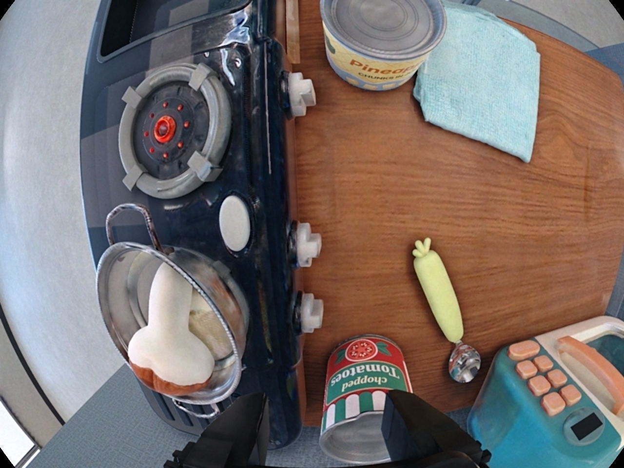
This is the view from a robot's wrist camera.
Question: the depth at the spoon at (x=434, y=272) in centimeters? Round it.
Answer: About 16 centimeters

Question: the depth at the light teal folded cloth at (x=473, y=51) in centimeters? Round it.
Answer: About 13 centimeters

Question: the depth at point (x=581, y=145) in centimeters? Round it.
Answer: About 14 centimeters

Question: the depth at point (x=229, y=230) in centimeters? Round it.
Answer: About 13 centimeters

